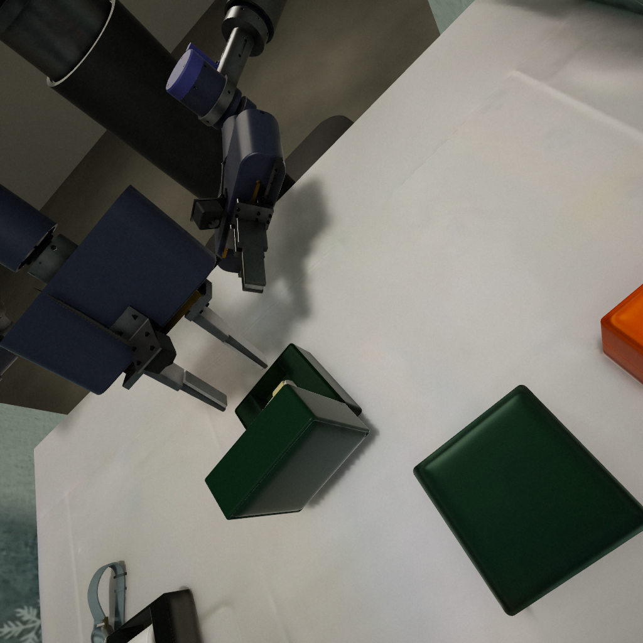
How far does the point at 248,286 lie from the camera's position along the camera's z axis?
39.7cm

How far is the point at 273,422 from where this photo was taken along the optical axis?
32.2 cm

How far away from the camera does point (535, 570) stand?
0.260 meters

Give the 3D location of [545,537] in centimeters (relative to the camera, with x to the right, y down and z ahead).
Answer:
(13.7, 13.1, 26.3)

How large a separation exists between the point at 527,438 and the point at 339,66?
2.026m

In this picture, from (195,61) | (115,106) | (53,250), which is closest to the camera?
(53,250)

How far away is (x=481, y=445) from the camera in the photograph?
0.300 meters

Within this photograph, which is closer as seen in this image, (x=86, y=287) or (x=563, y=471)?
(x=563, y=471)

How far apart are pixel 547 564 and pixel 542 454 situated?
63mm

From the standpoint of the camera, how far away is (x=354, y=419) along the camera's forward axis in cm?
38.3

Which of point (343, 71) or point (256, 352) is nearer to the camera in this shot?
point (256, 352)

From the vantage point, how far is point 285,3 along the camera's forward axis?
0.613m

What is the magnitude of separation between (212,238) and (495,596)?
117.6 cm

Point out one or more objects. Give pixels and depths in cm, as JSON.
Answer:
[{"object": "blue watch", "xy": [120, 601], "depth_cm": 52.5}, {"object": "green watch box", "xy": [281, 454], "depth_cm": 31.1}]

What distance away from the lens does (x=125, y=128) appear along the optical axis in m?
0.667

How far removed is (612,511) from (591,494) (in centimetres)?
1.3

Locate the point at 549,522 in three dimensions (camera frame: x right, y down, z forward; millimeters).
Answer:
(140, 123, 264)

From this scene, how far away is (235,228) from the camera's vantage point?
17.55 inches
